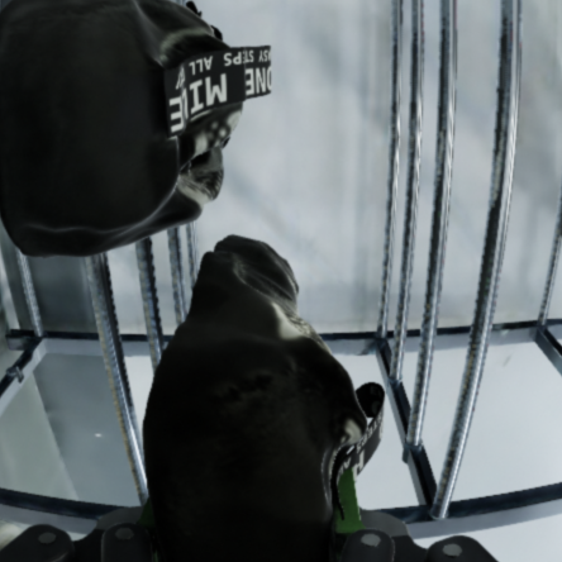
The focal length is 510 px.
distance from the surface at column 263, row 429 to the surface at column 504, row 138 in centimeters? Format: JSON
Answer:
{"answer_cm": 13.2}
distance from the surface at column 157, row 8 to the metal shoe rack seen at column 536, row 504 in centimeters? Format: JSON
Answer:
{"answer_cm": 30.9}
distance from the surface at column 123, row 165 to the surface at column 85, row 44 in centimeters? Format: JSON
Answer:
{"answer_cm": 3.0}
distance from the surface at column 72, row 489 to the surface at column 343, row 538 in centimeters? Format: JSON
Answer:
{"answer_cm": 57.2}
